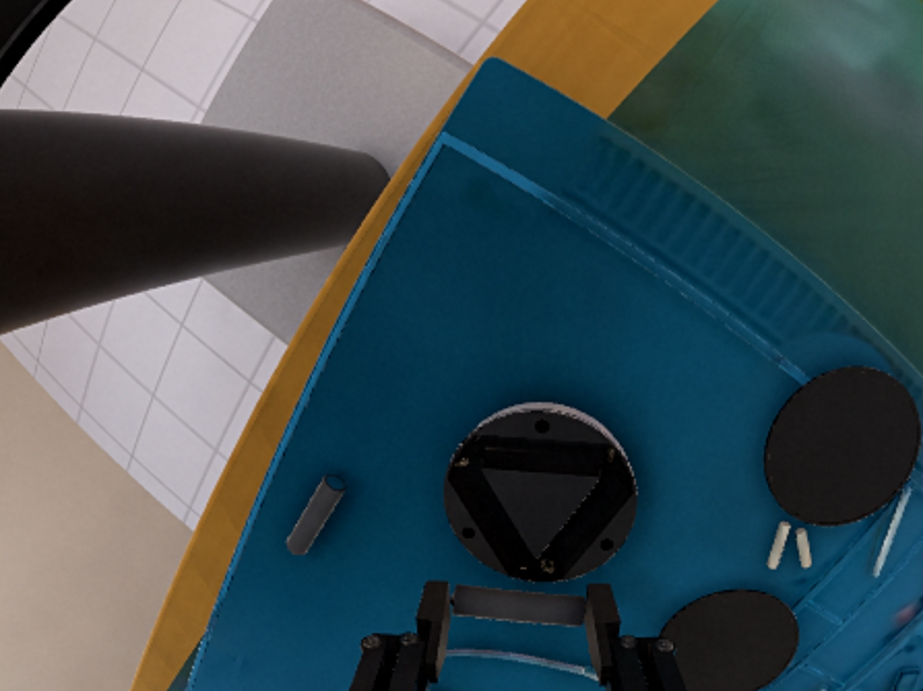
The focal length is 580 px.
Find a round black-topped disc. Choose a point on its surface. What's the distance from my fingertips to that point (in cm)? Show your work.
Where the fingertips would meet: at (517, 606), depth ≈ 17.8 cm
Round black-topped disc: at (552, 489), depth ≈ 19.0 cm
Ahead = object depth − fingertip depth = 19.0 − 17.8 = 1.2 cm
Right of the fingertips ≈ 1.2 cm
Down from the fingertips ≈ -3.6 cm
Straight-line distance = √(ahead² + right² + down²) = √(1.2² + 1.2² + (-3.6)²) = 4.0 cm
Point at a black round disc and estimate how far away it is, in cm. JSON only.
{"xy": [870, 458], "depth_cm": 18.7}
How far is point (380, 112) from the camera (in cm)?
66.7
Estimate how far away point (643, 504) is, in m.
0.214
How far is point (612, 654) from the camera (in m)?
0.148
